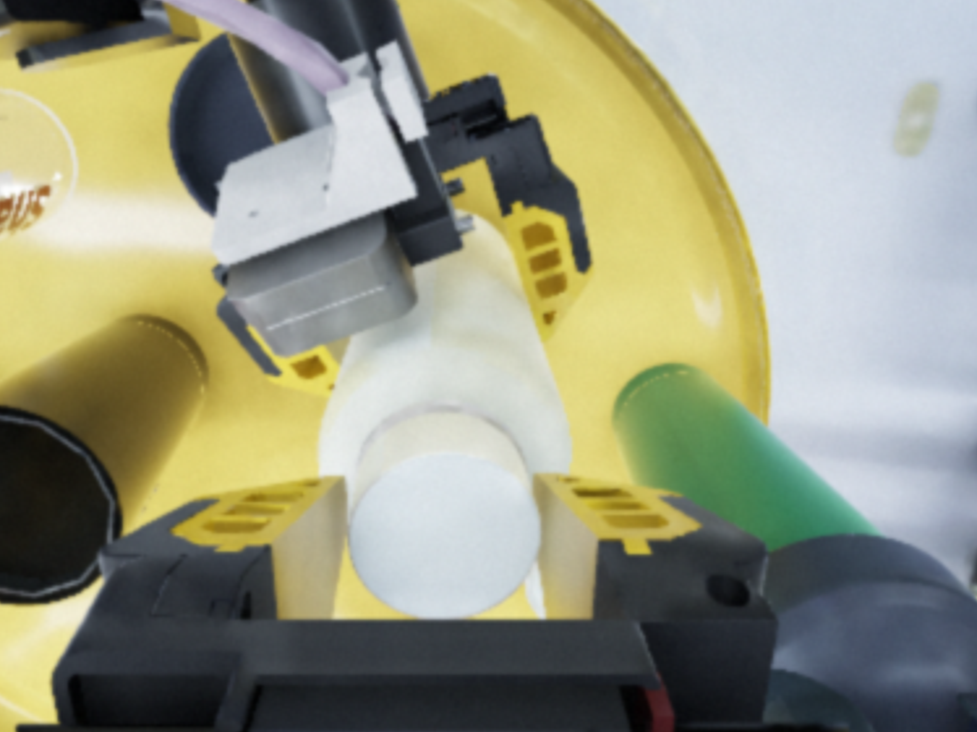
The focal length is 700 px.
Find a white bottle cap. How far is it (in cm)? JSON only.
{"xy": [440, 505], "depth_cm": 15.3}
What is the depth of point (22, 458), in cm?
33.7
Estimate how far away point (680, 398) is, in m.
0.345
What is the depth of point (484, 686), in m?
0.079
